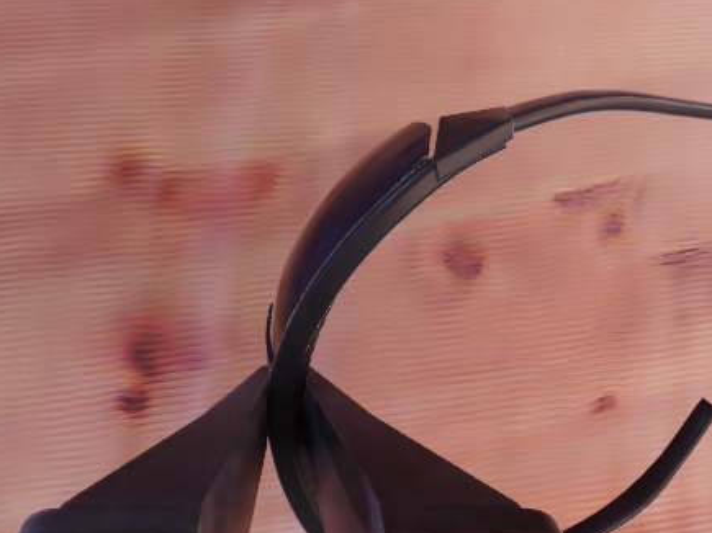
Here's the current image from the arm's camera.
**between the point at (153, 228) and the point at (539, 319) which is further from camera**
point at (539, 319)

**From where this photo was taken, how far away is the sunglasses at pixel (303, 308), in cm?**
14.0

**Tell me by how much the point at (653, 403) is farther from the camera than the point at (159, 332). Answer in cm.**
7.7

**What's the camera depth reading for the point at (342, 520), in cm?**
12.5

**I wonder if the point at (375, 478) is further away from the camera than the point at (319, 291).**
nope

